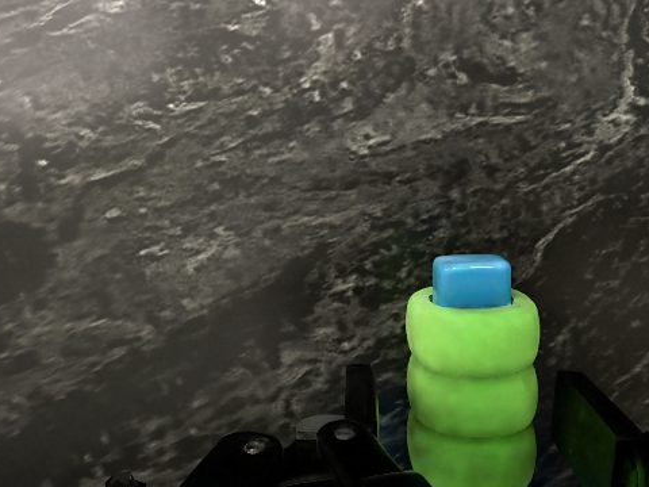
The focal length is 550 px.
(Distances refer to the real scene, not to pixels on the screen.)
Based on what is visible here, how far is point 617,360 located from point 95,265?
0.614ft

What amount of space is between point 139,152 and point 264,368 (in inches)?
3.43

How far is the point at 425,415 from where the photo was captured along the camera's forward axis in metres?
0.148

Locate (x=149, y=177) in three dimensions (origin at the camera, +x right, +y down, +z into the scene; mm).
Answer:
(-60, -22, 187)

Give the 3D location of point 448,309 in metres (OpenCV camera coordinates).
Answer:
(0.032, 0.017, 0.144)

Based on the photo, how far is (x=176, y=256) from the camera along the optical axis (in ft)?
0.630

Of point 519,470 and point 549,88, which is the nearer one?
point 519,470

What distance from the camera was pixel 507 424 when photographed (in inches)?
5.60

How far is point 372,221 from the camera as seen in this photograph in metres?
0.187

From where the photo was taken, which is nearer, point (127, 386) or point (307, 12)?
point (307, 12)

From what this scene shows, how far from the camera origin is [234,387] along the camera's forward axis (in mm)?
201

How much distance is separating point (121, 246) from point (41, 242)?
0.093 feet

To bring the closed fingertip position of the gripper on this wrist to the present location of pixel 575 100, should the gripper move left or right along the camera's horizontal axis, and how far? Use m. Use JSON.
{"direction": "right", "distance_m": 0.042}

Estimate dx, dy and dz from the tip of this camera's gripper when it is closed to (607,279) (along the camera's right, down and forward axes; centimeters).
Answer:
(5.8, -3.3, 2.4)

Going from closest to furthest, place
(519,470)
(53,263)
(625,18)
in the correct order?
1. (519,470)
2. (625,18)
3. (53,263)

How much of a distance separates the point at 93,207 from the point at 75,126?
0.091 ft

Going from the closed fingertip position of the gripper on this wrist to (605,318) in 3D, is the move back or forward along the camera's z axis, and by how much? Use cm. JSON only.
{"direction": "forward", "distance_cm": 2.7}

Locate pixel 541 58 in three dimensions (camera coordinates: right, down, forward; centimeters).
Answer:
(7.0, -5.9, 17.5)

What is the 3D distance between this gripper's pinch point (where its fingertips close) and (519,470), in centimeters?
2.7

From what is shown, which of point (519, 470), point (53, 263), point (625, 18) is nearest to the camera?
point (519, 470)

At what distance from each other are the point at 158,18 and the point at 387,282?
4.53 inches

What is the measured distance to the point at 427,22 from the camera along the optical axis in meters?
0.175

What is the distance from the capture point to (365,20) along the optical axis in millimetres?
175

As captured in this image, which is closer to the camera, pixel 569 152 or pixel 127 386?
pixel 569 152

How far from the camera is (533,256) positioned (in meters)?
0.188

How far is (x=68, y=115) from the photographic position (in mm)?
184

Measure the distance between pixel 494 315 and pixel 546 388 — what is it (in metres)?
0.077
